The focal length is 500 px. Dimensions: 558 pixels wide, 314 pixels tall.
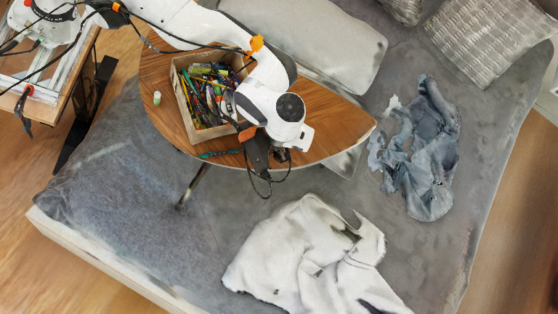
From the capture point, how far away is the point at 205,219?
1.840 meters

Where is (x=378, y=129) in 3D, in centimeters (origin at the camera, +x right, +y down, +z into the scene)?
(43.2, -12.1, 215.0)

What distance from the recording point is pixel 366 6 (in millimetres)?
2368

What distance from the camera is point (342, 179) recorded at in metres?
2.029

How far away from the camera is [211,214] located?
1.848 metres

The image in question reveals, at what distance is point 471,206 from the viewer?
7.183ft

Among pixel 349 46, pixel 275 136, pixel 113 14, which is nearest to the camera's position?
pixel 113 14

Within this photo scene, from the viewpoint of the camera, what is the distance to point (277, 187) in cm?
194.0

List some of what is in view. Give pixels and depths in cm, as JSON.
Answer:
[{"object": "blue cloth", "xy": [421, 177], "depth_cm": 209.9}, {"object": "white jacket", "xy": [318, 246], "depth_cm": 184.3}, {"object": "patterned cushion", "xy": [500, 41], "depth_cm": 227.0}]

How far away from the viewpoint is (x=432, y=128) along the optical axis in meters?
2.199

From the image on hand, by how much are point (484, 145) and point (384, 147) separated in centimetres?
55.4

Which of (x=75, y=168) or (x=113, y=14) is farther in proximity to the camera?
(x=75, y=168)

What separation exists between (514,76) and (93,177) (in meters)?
2.049

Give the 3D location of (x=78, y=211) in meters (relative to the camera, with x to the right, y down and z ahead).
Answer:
(-0.711, 0.192, 1.758)

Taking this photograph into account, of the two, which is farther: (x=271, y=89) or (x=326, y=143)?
(x=326, y=143)

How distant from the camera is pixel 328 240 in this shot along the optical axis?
1.869 metres

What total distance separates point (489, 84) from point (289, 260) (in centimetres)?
133.4

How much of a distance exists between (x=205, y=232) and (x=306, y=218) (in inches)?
14.81
